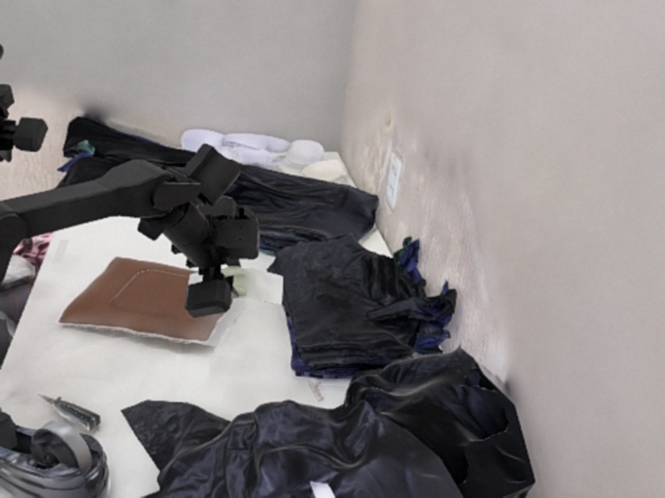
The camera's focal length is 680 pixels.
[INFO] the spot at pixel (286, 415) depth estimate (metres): 0.86
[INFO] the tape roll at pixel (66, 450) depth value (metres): 0.84
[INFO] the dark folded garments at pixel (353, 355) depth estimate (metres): 1.11
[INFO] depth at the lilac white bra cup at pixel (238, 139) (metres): 1.95
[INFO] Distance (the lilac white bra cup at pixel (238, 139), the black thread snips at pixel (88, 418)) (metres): 1.12
